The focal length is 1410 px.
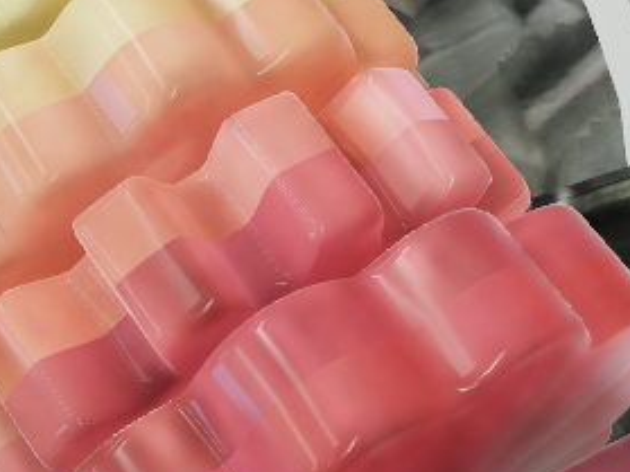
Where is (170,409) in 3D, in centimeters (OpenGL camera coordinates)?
(-2.4, -2.9, -23.7)

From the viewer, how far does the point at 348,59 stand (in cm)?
28.1

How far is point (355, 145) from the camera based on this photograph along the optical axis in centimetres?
27.0

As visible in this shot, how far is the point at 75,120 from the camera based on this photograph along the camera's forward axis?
0.262m

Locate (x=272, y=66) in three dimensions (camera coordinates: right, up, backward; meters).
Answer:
(-0.008, 0.032, -0.268)

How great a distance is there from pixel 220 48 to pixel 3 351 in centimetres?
6.7

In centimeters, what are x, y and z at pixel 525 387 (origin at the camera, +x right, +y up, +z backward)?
(3.7, -2.7, -24.5)

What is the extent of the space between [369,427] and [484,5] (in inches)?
7.75

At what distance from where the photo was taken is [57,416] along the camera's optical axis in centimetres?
24.7

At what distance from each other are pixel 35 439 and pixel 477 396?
7.8cm

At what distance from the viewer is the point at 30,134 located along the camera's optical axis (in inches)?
10.21

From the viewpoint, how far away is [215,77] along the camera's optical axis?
0.260m

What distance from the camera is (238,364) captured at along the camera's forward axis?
0.230m

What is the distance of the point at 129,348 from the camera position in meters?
0.256

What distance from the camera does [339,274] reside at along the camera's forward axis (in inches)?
10.15
